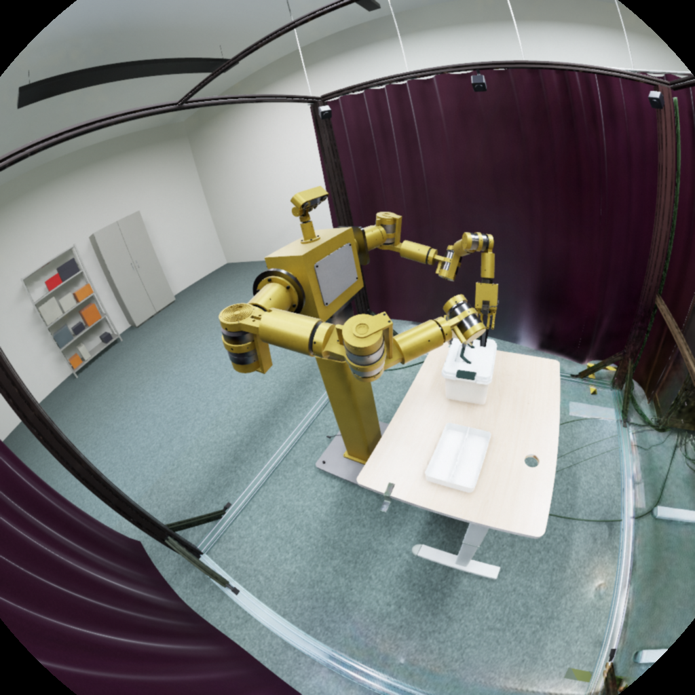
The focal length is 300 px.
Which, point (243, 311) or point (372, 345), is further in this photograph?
point (243, 311)

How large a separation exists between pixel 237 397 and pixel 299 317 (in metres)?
1.95

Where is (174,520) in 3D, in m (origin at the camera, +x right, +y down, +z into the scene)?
(-1.072, 1.076, 1.457)

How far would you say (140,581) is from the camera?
0.91 meters

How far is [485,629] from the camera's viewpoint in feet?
2.52

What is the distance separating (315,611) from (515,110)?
117.44 inches

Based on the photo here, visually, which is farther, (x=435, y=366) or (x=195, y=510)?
(x=195, y=510)

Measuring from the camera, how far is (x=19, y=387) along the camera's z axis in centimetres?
54.5

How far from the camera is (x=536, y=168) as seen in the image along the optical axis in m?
1.43

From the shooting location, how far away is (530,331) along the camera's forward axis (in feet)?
6.75

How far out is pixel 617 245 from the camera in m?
1.33

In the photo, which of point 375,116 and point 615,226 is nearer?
point 615,226

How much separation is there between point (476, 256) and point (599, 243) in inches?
36.68

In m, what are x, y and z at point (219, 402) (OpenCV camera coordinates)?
(-1.057, 0.457, 2.329)

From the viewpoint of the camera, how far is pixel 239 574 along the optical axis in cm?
116.9

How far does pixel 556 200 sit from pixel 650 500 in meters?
1.88

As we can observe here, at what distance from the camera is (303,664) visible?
77.2 centimetres
